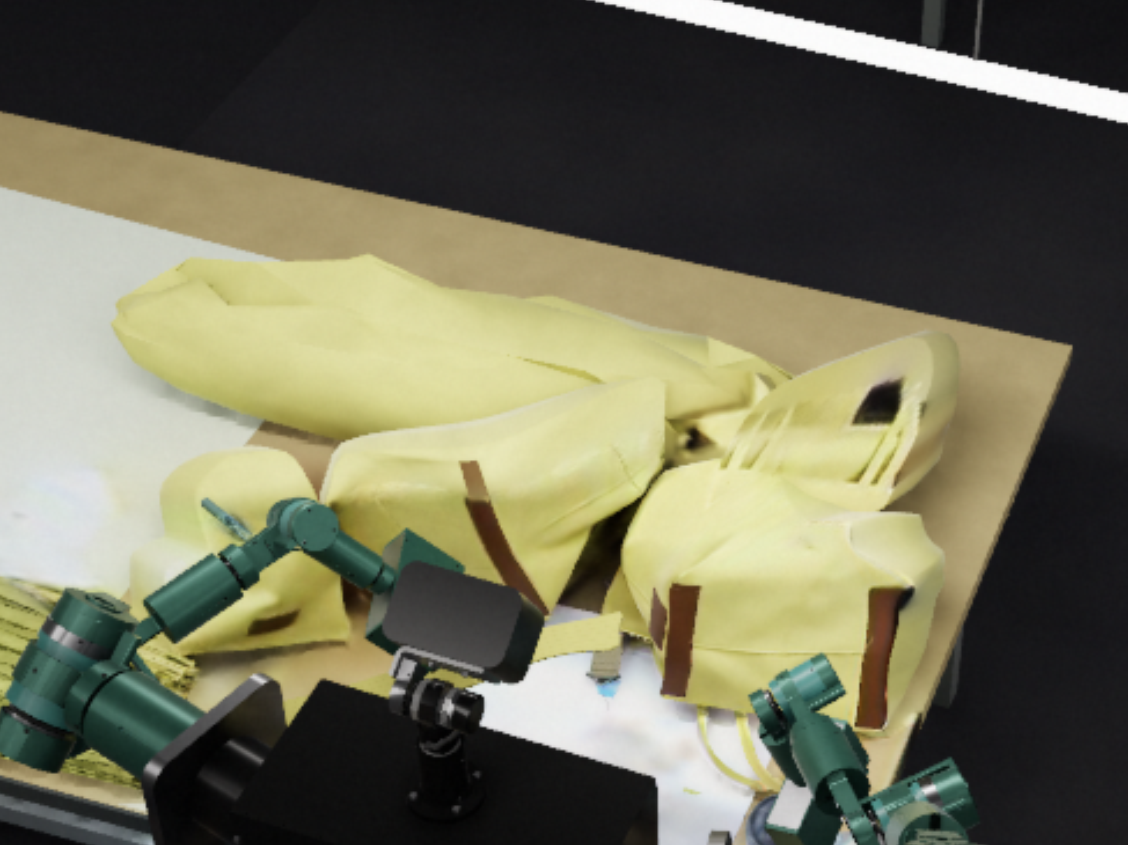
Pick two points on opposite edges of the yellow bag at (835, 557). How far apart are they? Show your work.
Actual span ≈ 39.8 cm
Endpoints: (646, 496), (940, 591)
Span in the image = √((940 − 646)² + (591 − 496)²) = 309 px
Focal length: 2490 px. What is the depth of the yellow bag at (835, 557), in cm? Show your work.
Depth = focal length × actual span / span in the image = 2490 × 39.8 / 309 = 320.7 cm
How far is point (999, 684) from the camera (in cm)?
418.9
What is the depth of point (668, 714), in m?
3.108
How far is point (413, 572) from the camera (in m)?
2.026
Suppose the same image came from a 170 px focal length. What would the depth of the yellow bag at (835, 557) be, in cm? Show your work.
Depth = focal length × actual span / span in the image = 170 × 39.8 / 309 = 21.9 cm
